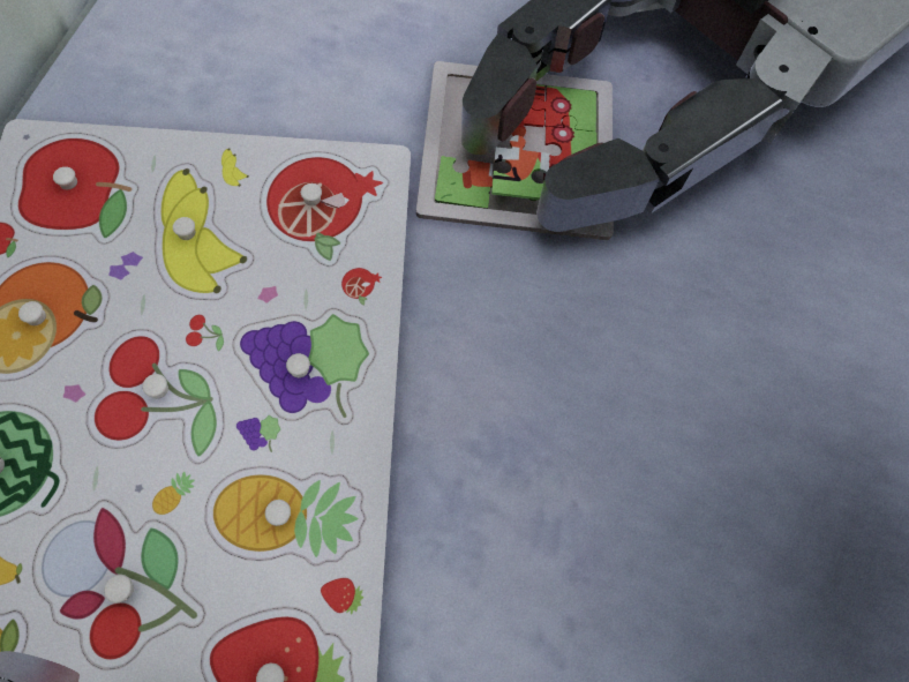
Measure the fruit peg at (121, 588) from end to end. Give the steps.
Real size ~ 6.2 cm
Edges: (82, 513), (149, 640)
Size in pixels = sqrt((149 - 82)**2 + (640 - 513)**2) = 144 px
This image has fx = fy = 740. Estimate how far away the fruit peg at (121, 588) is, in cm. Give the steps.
Distance from the camera = focal length * real size / size in pixels = 740 * 6.2 / 144 = 31.9 cm
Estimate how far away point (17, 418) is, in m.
0.340
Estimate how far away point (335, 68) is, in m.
0.445
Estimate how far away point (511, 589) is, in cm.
32.9
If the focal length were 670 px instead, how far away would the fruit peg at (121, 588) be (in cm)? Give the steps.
Distance from the camera = focal length * real size / size in pixels = 670 * 6.2 / 144 = 28.8 cm
